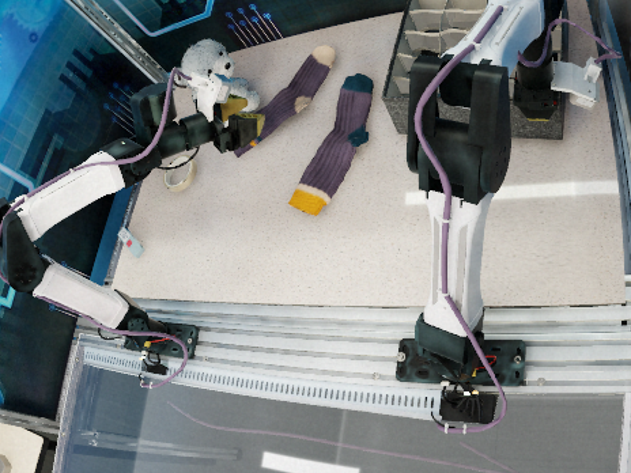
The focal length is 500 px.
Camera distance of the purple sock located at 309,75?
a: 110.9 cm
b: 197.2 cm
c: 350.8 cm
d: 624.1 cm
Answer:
a: 110.9 cm
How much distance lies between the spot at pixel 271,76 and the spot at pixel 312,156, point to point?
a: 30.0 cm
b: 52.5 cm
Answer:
a: 30.0 cm
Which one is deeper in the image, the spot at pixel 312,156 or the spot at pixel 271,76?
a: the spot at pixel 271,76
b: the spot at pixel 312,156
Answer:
a: the spot at pixel 271,76
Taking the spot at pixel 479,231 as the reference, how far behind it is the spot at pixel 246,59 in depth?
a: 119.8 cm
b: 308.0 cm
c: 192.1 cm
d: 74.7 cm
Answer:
d: 74.7 cm
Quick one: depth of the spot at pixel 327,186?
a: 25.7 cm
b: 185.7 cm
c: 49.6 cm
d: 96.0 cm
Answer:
d: 96.0 cm
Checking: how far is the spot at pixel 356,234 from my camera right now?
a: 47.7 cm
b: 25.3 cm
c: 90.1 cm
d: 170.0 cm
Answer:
c: 90.1 cm
